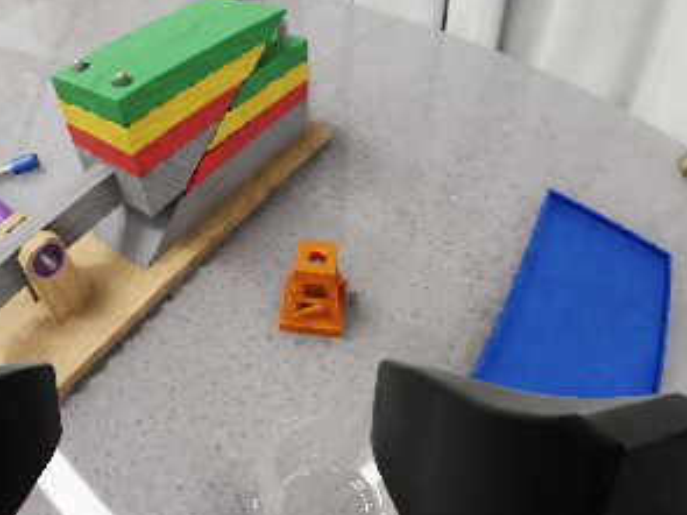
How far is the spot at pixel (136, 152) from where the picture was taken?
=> 7.0 inches
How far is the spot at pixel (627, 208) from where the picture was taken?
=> 11.9 inches
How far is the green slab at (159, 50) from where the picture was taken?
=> 7.3 inches
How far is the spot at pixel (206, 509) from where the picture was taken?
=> 6.3 inches
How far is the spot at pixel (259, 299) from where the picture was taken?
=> 9.0 inches
